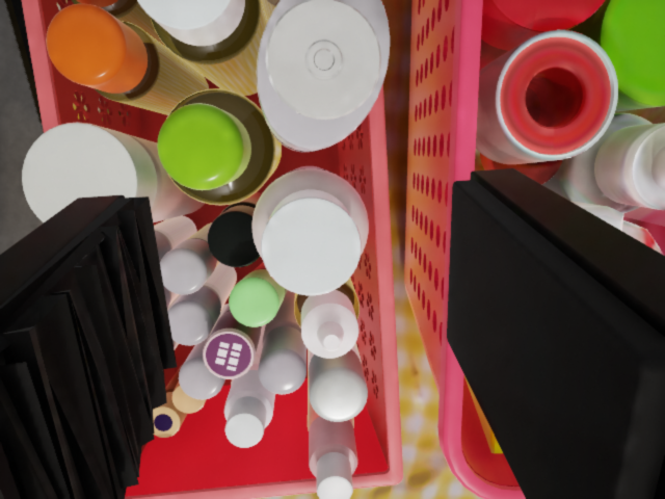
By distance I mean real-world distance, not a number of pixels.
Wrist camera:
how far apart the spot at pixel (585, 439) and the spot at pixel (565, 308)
0.4 in
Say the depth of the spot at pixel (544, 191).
2.6 in
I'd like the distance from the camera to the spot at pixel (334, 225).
5.2 in
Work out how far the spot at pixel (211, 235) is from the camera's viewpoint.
7.8 in
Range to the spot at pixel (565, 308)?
1.8 in
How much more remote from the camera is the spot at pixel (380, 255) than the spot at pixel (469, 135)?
2.8 in
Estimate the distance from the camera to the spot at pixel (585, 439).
1.7 in
